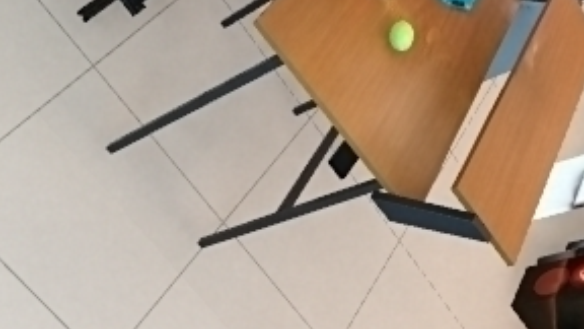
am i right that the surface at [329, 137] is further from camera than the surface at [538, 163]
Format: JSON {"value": true}
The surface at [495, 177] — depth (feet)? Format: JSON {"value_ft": 4.9}
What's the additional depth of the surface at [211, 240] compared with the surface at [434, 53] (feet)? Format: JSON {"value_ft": 1.2}
